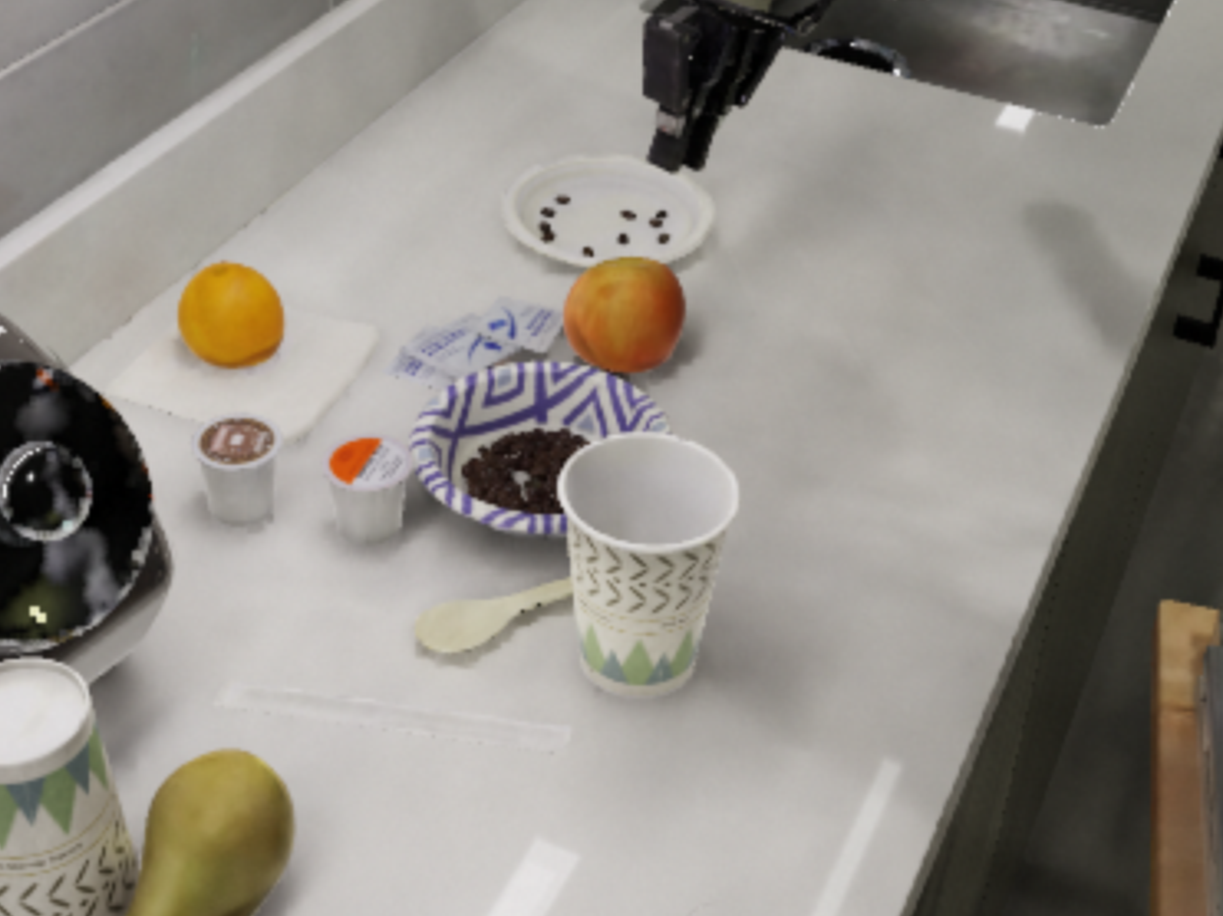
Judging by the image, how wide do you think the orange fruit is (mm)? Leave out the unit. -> 63
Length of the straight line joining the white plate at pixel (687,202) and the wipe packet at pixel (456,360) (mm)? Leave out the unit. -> 250
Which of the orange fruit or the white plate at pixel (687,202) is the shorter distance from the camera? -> orange fruit
